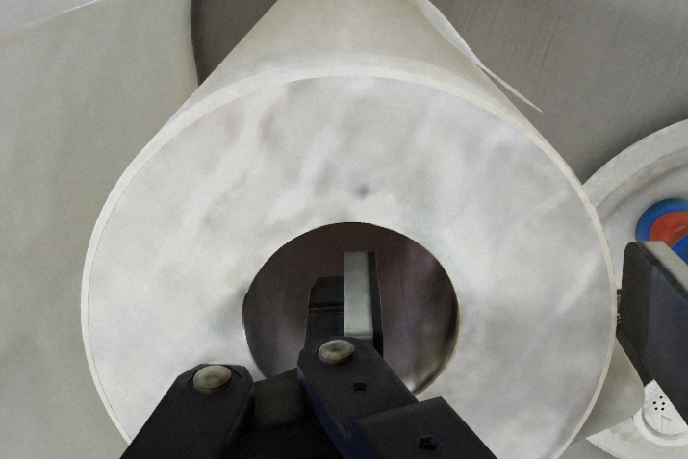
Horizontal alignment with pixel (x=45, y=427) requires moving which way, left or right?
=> Left
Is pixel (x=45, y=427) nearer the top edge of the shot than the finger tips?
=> No
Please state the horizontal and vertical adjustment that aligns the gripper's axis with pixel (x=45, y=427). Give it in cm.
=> Left by 10.4 cm, down by 4.2 cm
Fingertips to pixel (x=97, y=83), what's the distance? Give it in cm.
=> 15.7 cm
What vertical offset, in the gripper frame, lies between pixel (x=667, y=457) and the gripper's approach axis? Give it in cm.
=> Down by 23.7 cm
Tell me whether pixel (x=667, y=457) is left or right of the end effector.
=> Right
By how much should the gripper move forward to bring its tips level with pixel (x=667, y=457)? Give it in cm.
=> 23.7 cm
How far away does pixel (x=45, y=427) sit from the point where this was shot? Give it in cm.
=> 18.6 cm
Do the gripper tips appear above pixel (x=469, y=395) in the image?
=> Yes
